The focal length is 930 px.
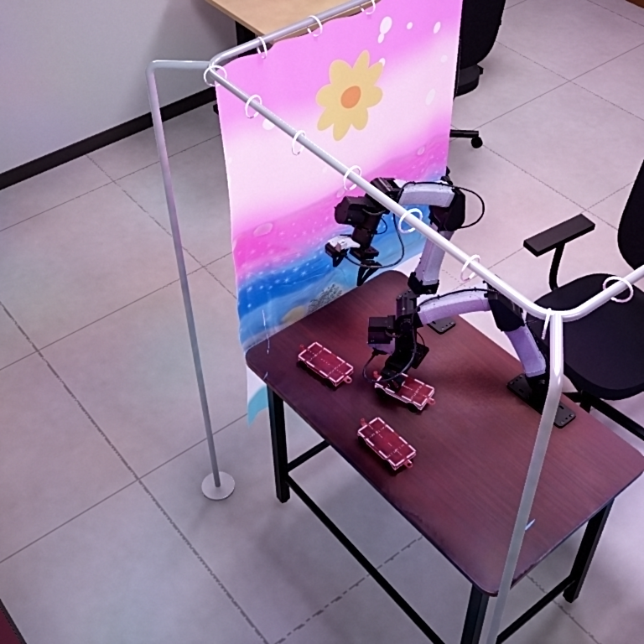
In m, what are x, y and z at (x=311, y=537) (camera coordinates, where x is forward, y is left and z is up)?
(3.130, 0.035, -0.726)

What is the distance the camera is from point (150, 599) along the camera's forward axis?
298.0 centimetres

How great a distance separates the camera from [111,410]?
11.571 ft

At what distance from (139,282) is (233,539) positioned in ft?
4.49

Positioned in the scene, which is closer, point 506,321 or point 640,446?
point 506,321

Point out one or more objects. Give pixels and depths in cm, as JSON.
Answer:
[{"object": "red toy carriage", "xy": [330, 362], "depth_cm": 262.8}]

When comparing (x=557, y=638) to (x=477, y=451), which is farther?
(x=557, y=638)

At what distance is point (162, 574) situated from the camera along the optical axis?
3040 millimetres

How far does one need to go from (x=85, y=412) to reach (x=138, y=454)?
0.30 metres

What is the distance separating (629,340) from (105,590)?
190.5 cm

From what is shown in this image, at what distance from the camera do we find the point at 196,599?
2978mm

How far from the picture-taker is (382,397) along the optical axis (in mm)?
2590

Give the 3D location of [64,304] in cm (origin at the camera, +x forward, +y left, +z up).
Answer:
(393.3, 109.4, 7.3)

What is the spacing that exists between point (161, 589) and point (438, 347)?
47.35 inches

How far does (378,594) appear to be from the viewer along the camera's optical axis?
298.0 cm

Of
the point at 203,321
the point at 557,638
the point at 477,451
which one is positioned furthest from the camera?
the point at 203,321

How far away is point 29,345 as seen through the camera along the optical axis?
12.365ft

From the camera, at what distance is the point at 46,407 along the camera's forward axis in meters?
3.54
